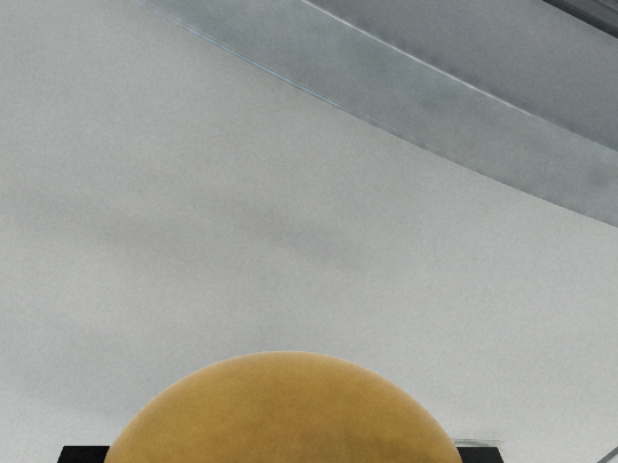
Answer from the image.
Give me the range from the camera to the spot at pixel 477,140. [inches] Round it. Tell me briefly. Around 3 inches.
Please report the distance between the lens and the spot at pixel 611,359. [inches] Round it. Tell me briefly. It's about 7 inches away.
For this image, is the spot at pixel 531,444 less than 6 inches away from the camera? no
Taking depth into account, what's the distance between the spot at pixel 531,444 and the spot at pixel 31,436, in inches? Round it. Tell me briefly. Best guess: 5 inches.
